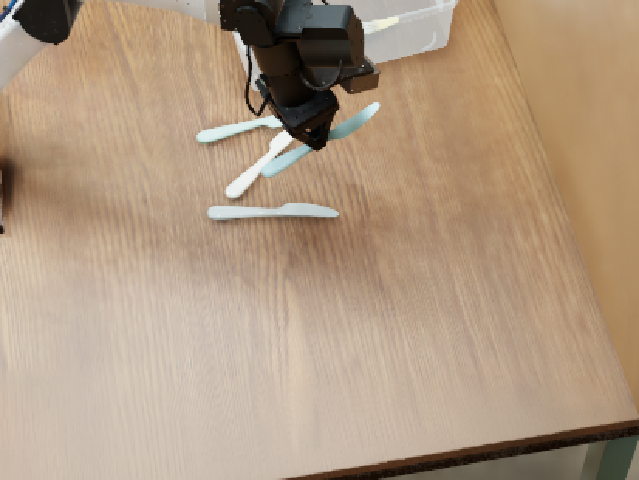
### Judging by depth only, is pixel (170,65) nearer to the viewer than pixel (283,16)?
No.

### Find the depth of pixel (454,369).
Approx. 1.72 m.

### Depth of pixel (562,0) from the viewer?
Approx. 1.70 m.

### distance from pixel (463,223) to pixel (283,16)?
Approx. 0.42 m.

